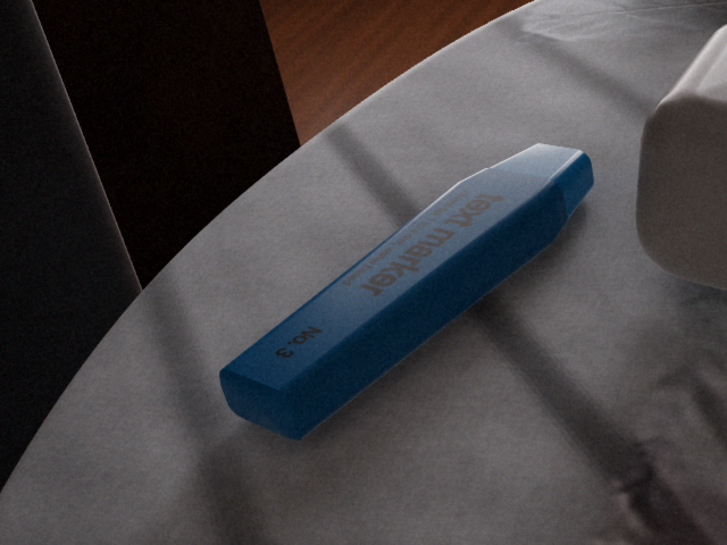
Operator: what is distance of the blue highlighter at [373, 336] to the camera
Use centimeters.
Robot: ~21.9 cm
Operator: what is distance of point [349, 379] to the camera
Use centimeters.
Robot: ~21.6 cm
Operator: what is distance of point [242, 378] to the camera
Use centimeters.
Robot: ~21.5 cm
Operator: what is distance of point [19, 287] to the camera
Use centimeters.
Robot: ~38.0 cm
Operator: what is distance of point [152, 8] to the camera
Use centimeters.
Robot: ~159.4 cm
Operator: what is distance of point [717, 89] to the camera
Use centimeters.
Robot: ~20.8 cm
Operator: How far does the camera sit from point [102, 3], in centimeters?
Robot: ~150.7 cm
